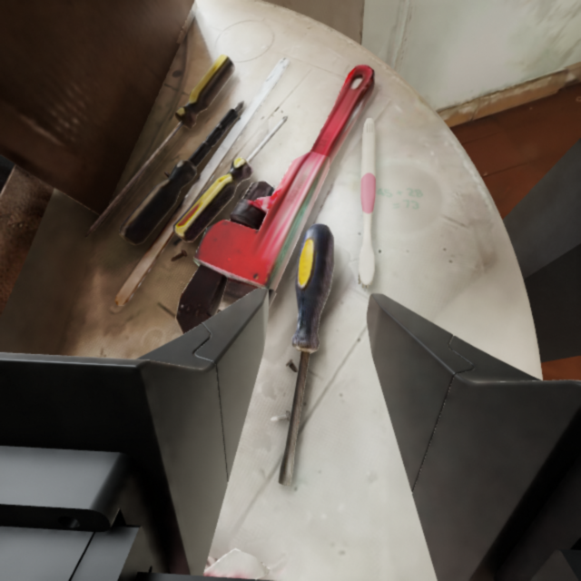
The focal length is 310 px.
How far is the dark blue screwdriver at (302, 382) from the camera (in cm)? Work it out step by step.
True span ≈ 17.3 cm
Edges: (292, 477), (320, 223)
Span in the image = √((320 - 292)² + (477 - 223)²) = 256 px
Depth = focal length · true span / span in the image = 310 · 17.3 / 256 = 20.9 cm
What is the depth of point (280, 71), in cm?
32.7
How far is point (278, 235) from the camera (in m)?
0.24
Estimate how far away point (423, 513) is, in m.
0.07
